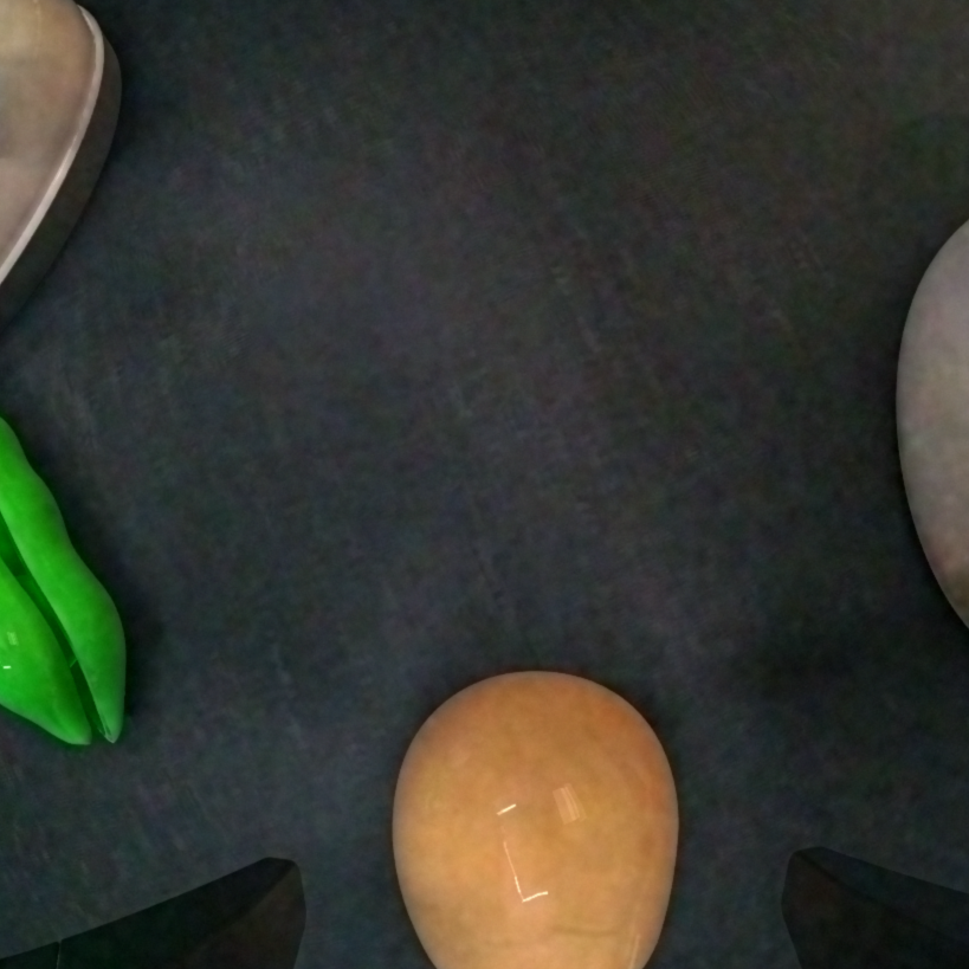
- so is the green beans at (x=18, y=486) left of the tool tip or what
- Yes.
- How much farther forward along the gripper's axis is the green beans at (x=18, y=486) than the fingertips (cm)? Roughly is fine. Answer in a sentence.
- The along-axis distance from the fingertips to the green beans at (x=18, y=486) works out to 2 cm.
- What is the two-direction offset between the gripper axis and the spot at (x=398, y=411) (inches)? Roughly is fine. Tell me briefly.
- Move 1 in left and 3 in up.
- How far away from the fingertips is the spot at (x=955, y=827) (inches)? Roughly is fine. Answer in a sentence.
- The distance from the fingertips to the spot at (x=955, y=827) is 4 in.
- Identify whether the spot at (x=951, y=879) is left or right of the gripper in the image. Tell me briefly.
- Measured against the claw, the spot at (x=951, y=879) lies right.
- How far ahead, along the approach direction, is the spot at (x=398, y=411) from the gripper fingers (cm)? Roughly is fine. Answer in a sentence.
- In the gripper's forward direction, the gap from the tips to the spot at (x=398, y=411) measures 4 cm.
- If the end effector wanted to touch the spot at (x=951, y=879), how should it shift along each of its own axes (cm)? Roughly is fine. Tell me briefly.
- It's 10 cm right, 4 cm down and 4 cm forward.
